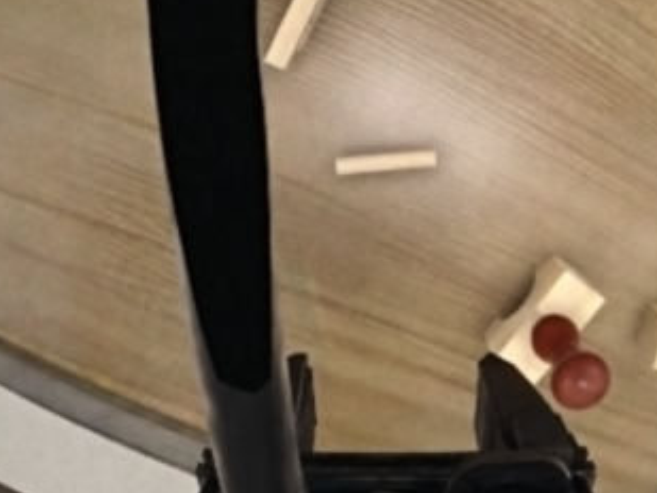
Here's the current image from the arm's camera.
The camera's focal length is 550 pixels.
What is the depth value of the round wooden stick at <385, 160>? Use inches. Reply in plain English. Measured from the camera, the round wooden stick at <385, 160> is 10.4 inches away.
If I drew a straight line from the round wooden stick at <385, 160> to the point at <9, 190>, how long would it be? Use inches. Reply in plain English. From the round wooden stick at <385, 160> to the point at <9, 190> it is 8.7 inches.
How far does the camera sit from the point at <328, 394>? Use inches. Reply in plain English. The depth at the point at <328, 394> is 12.4 inches.
how far away is the point at <154, 317> from the camera in this shot
Use inches. Reply in plain English. In this image, the depth of the point at <154, 317> is roughly 12.2 inches.
The point at <20, 281> — depth? Use inches. Reply in plain English. The distance between the lens and the point at <20, 281> is 12.3 inches.
